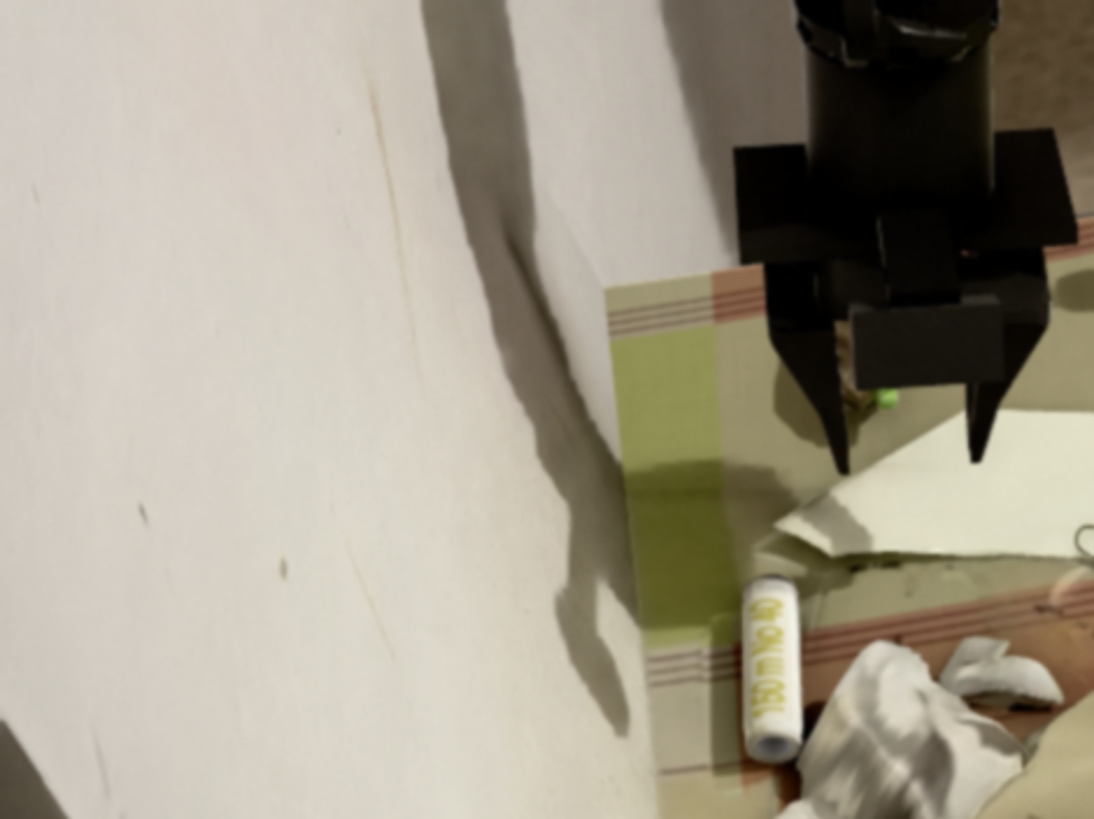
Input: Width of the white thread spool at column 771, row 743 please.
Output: around 0.019 metres
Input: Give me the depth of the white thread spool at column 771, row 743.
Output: around 0.954 metres
